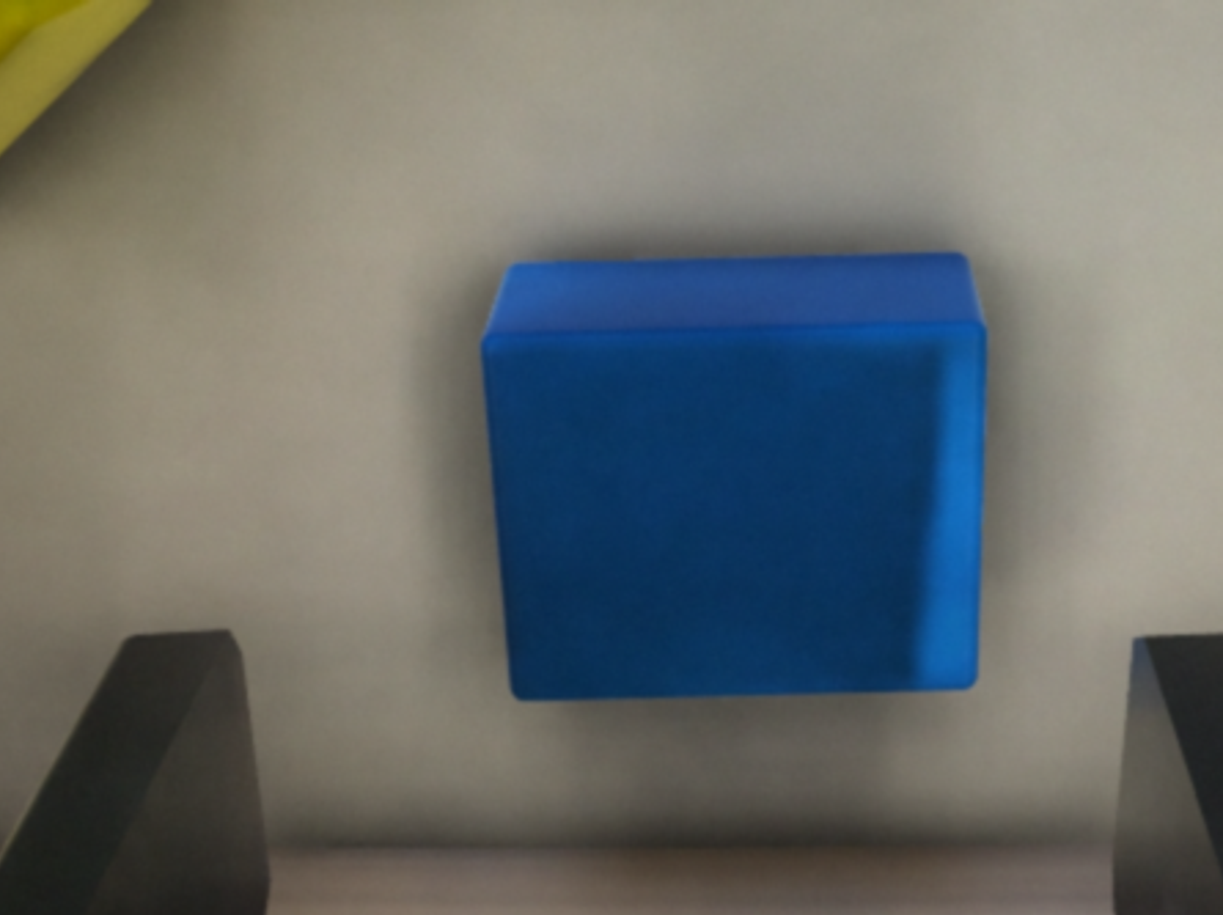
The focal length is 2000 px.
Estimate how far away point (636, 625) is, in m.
0.146
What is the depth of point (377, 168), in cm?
14.7
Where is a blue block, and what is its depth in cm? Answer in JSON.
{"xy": [743, 416], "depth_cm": 13.9}
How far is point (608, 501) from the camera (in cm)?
14.1
